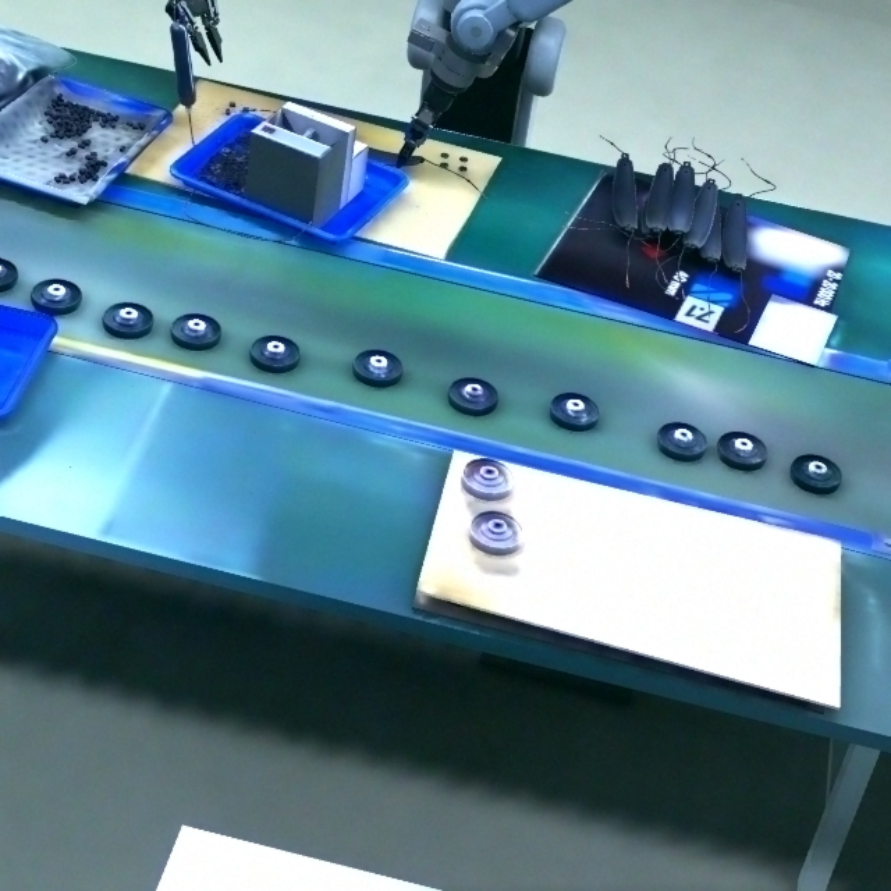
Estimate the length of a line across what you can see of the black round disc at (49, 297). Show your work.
Actual size: about 7.5 cm
Endpoints: (30, 297), (82, 297)
Apparent size = 82 - 30 = 52 px
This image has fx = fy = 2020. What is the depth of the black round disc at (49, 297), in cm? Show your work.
Distance = focal length * actual size / apparent size = 2020 * 7.5 / 52 = 291.3 cm
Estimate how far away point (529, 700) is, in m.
3.576
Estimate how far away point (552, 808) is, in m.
3.391
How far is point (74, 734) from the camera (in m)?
3.375
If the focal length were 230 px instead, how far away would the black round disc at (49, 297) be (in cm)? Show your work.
Distance = focal length * actual size / apparent size = 230 * 7.5 / 52 = 33.2 cm
